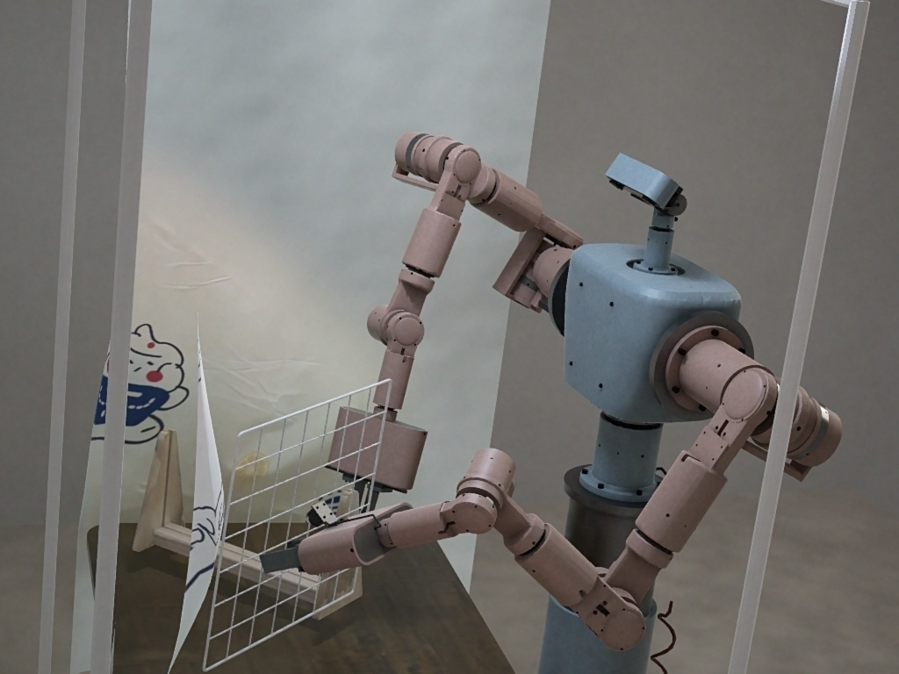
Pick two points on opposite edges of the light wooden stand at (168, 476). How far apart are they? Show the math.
Real span ~ 19.6 cm
Edge pixels: (161, 547), (173, 430)
Span in pixels = sqrt((173 - 161)**2 + (547 - 430)**2) = 118 px
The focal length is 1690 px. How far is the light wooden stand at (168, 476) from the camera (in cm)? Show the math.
Depth = focal length * real span / span in pixels = 1690 * 19.6 / 118 = 280.7 cm
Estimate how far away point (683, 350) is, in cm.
242.9
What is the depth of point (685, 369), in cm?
243.1
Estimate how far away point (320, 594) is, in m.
2.600
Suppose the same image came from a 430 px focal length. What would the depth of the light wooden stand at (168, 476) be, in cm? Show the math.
Depth = focal length * real span / span in pixels = 430 * 19.6 / 118 = 71.4 cm
